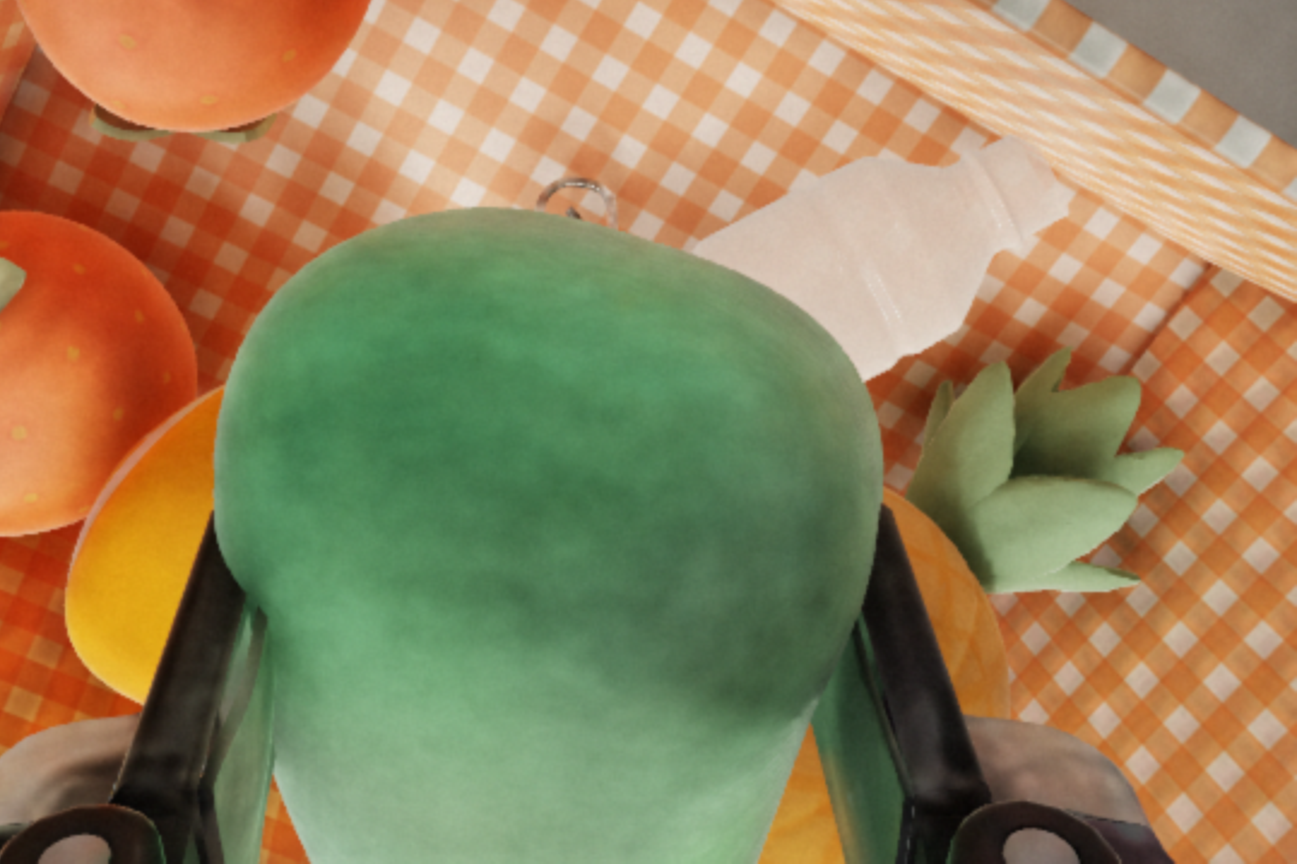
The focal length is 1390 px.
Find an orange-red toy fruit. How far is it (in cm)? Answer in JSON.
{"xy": [22, 352], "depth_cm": 20.1}
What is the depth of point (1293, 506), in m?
0.238
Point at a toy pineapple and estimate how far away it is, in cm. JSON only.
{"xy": [982, 453], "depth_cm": 24.2}
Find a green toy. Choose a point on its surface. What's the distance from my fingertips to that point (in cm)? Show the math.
Where the fingertips would meet: pixel (548, 555), depth ≈ 14.2 cm
Green toy: pixel (634, 516), depth ≈ 9.9 cm
Ahead = object depth − fingertip depth = 9.9 − 14.2 = -4.3 cm
Right of the fingertips ≈ 0.5 cm
Down from the fingertips ≈ -1.1 cm
Total distance = √(ahead² + right² + down²) = √((-4.3)² + 0.5² + (-1.1)²) = 4.5 cm
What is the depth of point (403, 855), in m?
0.125
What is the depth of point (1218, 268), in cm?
26.3
